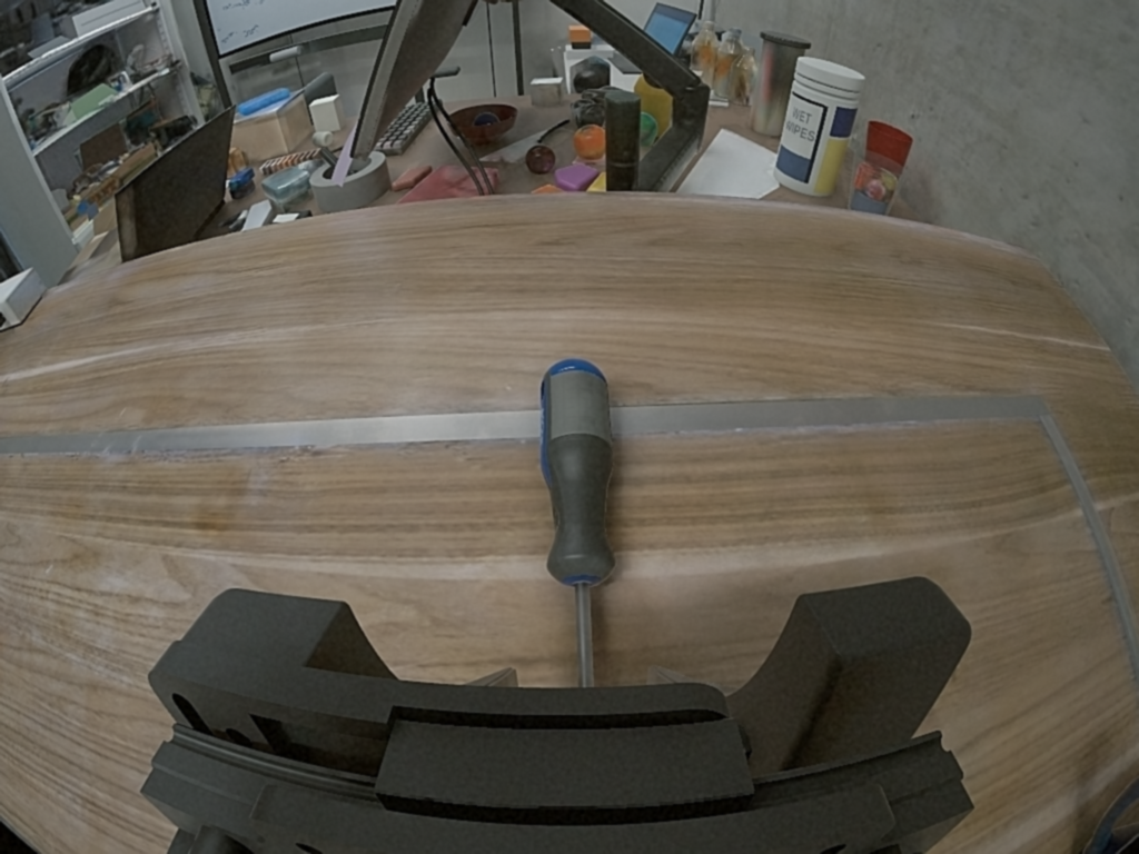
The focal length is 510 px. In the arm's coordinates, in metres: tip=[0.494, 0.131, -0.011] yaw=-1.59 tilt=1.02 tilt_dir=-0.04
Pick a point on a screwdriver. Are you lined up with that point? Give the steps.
Screwdriver: pixel (583, 421)
Where the gripper would land if it went straight down: (581, 689)
Error right in the picture ≈ 0.003 m
Error up in the picture ≈ 0.112 m
Picture right, in the arm's axes = (cos(yaw), sin(yaw)) = (cos(-1.59), sin(-1.59)) = (-0.019, -1.000)
Picture up, in the arm's axes = (-sin(yaw), cos(yaw)) = (1.000, -0.019)
Move = error right × picture right + error up × picture up = 0.003 × (-0.019, -1.000) + 0.112 × (1.000, -0.019) = (0.112, -0.005) m
Target = tip + move = (0.494, 0.131) + (0.112, -0.005) = (0.606, 0.126) m
Length of the move = √(0.112² + (-0.005)²) = 0.112 m
Lined up (within 0.02 m)? 0.112 ≥ 0.02, so no
